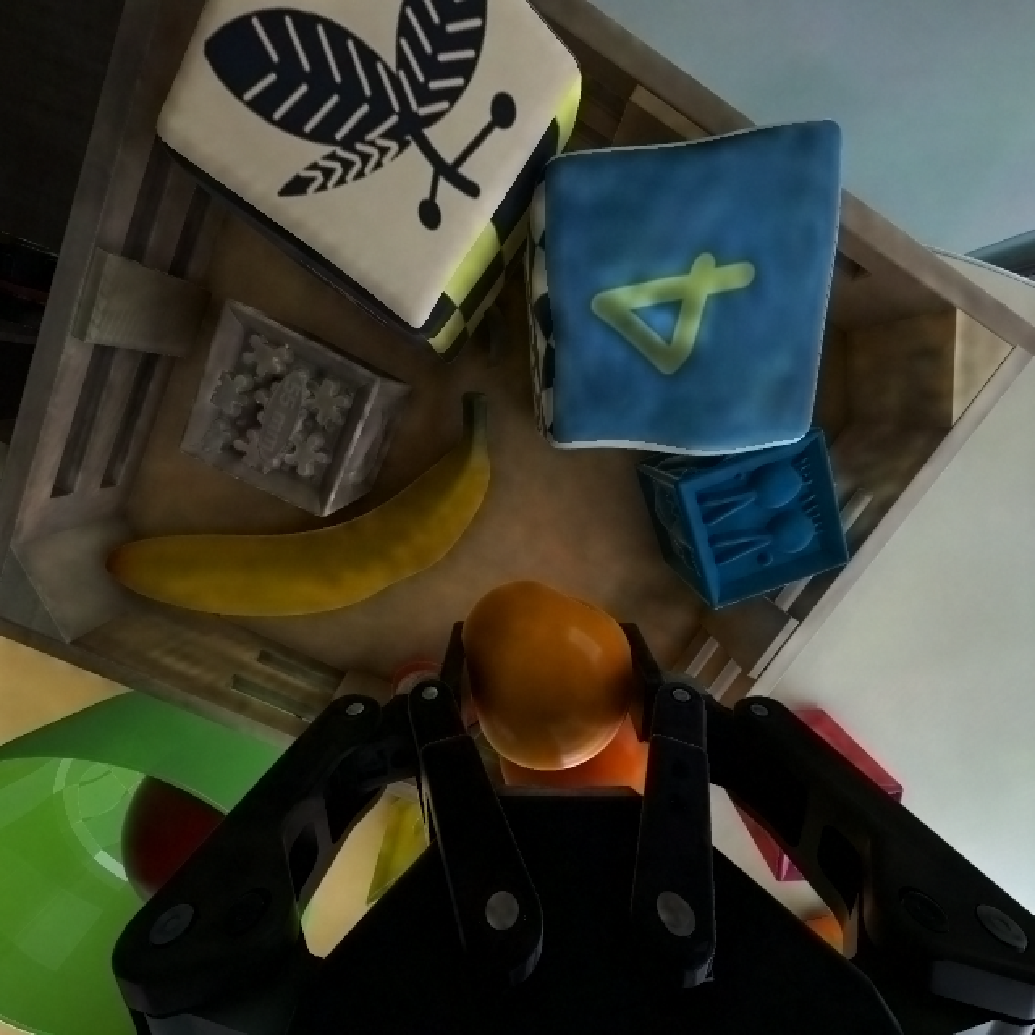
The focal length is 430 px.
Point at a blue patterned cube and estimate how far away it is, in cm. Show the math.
Pixel: (709, 354)
Endpoints: (525, 287), (829, 287)
Size in the image = 829 - 525 = 304 px
Actual size ~ 8.2 cm
Distance from the camera = focal length * actual size / size in the image = 430 * 8.2 / 304 = 11.6 cm
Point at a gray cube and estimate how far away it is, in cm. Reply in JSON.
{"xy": [324, 460], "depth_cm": 14.9}
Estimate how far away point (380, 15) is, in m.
0.098
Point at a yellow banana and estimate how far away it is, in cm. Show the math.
Pixel: (193, 565)
Endpoints: (171, 604), (489, 462)
Size in the image = sqrt((489 - 171)**2 + (604 - 462)**2) = 348 px
Actual size ~ 14.9 cm
Distance from the camera = focal length * actual size / size in the image = 430 * 14.9 / 348 = 18.4 cm
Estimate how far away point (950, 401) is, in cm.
15.3
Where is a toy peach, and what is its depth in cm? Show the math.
Pixel: (511, 639)
Endpoints: (535, 580), (568, 768)
Size in the image = sqrt((568 - 535)**2 + (768 - 580)**2) = 191 px
Actual size ~ 5.6 cm
Distance from the camera = focal length * actual size / size in the image = 430 * 5.6 / 191 = 12.6 cm
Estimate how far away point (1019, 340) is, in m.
0.148
